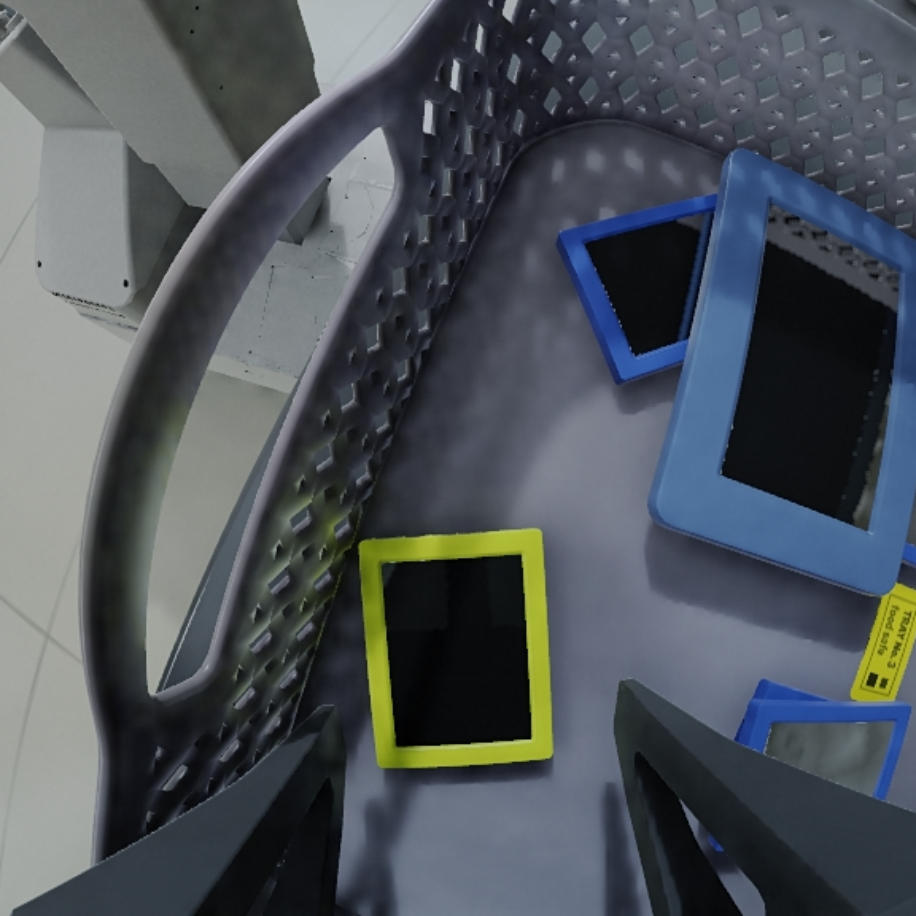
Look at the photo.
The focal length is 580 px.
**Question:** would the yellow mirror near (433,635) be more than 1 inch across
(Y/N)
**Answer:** Y

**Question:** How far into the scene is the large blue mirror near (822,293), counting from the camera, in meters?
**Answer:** 0.126 meters, roughly.

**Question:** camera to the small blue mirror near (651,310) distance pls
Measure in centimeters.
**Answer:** That's 13.2 centimeters.

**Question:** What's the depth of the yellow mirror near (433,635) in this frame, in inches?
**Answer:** 4.9 inches from the camera.

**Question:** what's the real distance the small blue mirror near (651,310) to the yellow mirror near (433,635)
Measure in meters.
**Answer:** Roughly 0.092 meters.

